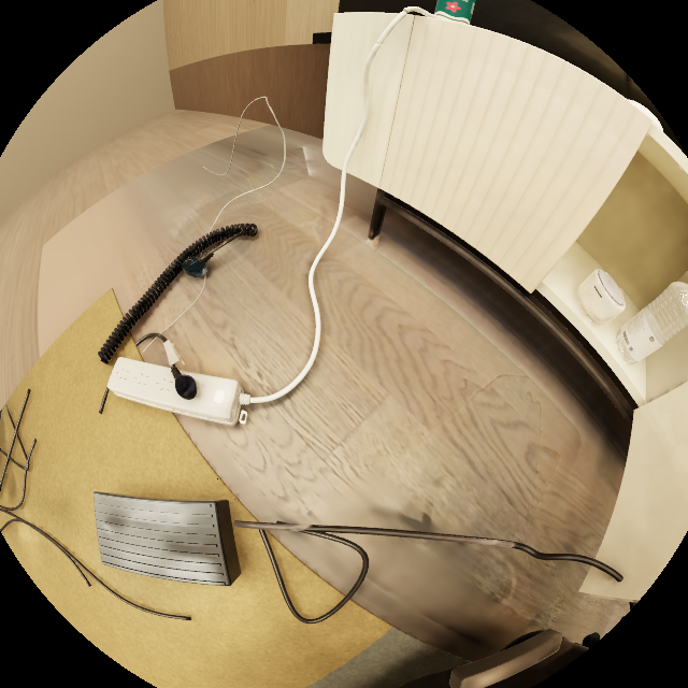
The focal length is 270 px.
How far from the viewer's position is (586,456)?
0.336 m

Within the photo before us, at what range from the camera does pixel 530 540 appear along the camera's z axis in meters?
0.268

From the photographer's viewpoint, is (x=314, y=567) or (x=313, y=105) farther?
(x=313, y=105)

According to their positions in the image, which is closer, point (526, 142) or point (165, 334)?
point (526, 142)

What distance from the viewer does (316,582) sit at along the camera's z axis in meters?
0.235

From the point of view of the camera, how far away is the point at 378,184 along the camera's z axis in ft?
1.300

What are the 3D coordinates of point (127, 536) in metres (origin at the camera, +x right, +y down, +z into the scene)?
(-0.252, 0.225, 0.183)

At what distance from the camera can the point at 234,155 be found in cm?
72.4

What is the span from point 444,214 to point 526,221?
0.125 m

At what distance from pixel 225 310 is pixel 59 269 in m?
0.630

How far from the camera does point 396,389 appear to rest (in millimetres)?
377

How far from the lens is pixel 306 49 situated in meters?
0.533

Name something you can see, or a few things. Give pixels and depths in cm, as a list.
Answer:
- white power strip [158, 381]: 30.8 cm
- white power cable [345, 169]: 37.4 cm
- cabinet door [457, 154]: 27.0 cm
- clear plastic bottle [630, 339]: 24.4 cm

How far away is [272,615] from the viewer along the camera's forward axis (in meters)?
0.203

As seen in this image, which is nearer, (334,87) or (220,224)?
(334,87)

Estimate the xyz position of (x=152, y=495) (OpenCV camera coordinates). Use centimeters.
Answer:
(-25.8, 20.3, 25.8)

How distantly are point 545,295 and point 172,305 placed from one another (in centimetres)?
61.0

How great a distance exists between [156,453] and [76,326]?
0.352 meters
